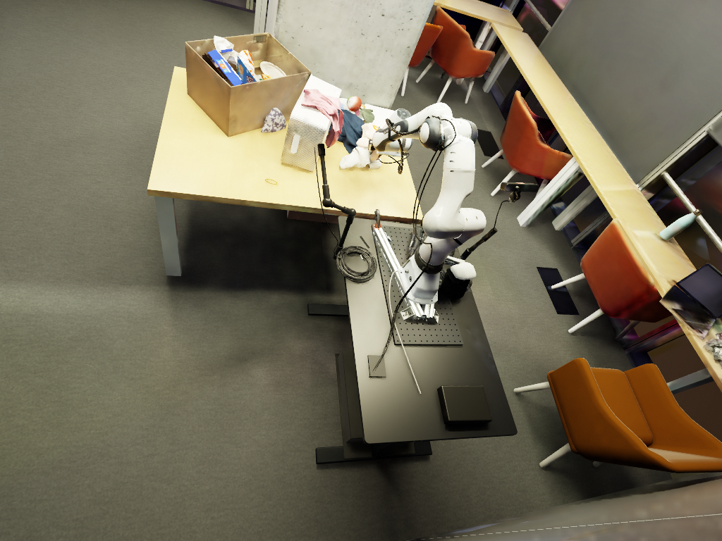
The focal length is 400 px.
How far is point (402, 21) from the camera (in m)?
2.081
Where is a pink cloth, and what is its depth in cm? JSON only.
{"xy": [319, 101], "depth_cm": 178.3}
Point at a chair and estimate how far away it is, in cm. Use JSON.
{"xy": [618, 432], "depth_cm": 177.2}
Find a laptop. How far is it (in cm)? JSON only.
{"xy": [689, 313], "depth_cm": 221.1}
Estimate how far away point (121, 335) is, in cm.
197.3
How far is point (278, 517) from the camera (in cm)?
174.4
